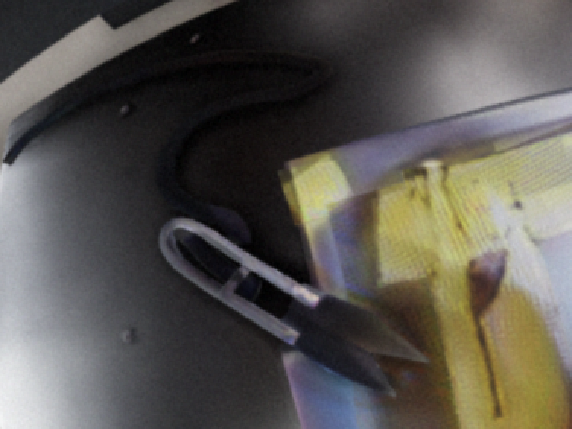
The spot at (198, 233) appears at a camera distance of 17.2 cm.
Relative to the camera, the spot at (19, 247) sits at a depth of 22.6 cm.
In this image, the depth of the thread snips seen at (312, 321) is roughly 14.7 cm.
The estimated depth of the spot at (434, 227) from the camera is 14.9 cm.
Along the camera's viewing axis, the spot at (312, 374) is 14.8 cm out.
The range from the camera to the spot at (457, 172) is 15.2 cm.
